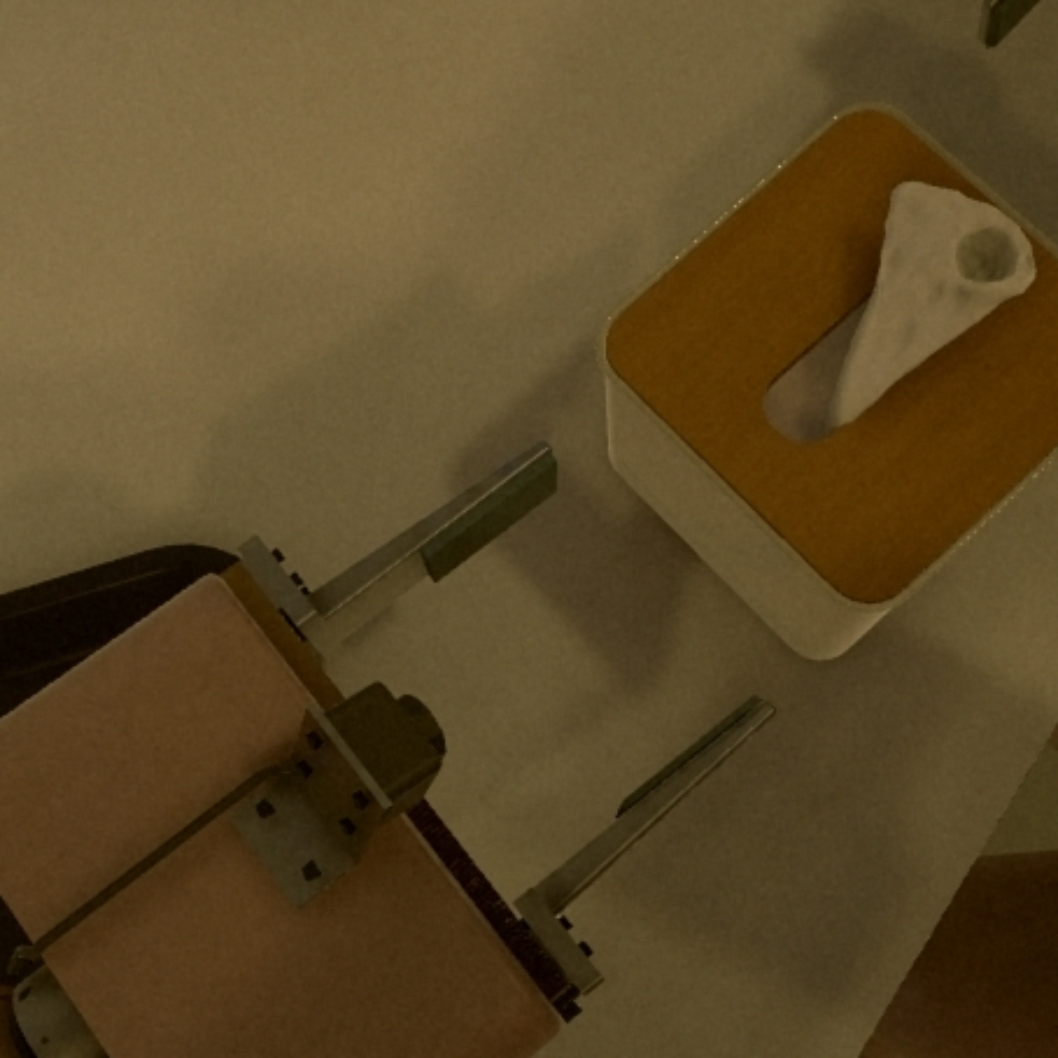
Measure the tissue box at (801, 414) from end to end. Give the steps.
True size ~ 13.5 cm
Endpoints: (675, 532), (1018, 214)
Apparent size = sqrt((1018 - 675)**2 + (532 - 214)**2) = 468 px
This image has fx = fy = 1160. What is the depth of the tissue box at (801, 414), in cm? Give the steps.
Distance = focal length * true size / apparent size = 1160 * 13.5 / 468 = 33.5 cm
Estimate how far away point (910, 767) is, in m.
0.386
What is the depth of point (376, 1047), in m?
0.258
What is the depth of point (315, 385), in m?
0.427
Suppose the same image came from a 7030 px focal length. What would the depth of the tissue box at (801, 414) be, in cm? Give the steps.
Distance = focal length * true size / apparent size = 7030 * 13.5 / 468 = 202.8 cm
